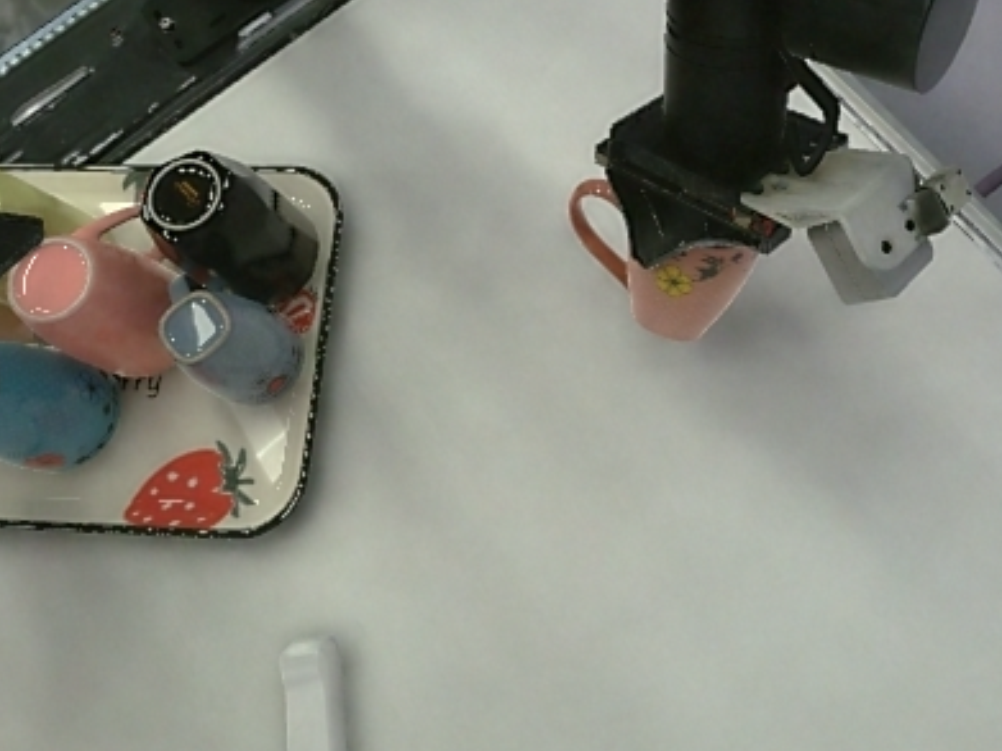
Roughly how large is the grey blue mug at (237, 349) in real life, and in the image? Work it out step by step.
True size ~ 10.0 cm
Edge pixels: (161, 320), (299, 373)
Size in the image = sqrt((299 - 161)**2 + (373 - 320)**2) = 148 px
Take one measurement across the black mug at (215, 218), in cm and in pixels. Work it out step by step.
True size ~ 12.8 cm
Edge pixels: (154, 169), (302, 288)
Size in the image = sqrt((302 - 154)**2 + (288 - 169)**2) = 190 px
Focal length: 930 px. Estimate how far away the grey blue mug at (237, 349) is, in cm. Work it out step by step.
Distance from the camera = focal length * true size / size in the image = 930 * 10.0 / 148 = 62.8 cm
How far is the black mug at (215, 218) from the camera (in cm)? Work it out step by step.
Distance from the camera = focal length * true size / size in the image = 930 * 12.8 / 190 = 62.7 cm
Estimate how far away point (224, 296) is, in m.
0.59
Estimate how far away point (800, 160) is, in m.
0.41
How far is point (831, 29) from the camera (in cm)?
34.3
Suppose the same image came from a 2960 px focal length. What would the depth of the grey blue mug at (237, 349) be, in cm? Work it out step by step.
Distance from the camera = focal length * true size / size in the image = 2960 * 10.0 / 148 = 200.0 cm
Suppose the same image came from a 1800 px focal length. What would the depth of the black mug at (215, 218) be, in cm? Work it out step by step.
Distance from the camera = focal length * true size / size in the image = 1800 * 12.8 / 190 = 121.3 cm
